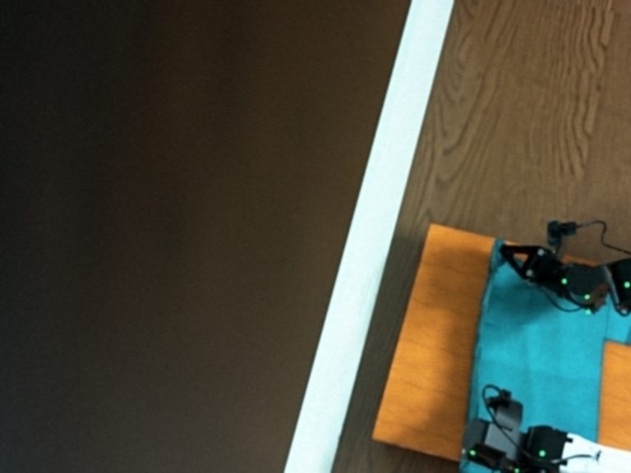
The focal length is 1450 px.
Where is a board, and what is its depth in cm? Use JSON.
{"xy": [419, 378], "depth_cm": 271.5}
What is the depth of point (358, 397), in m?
2.801
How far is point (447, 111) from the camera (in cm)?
300.7
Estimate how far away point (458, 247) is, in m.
2.804
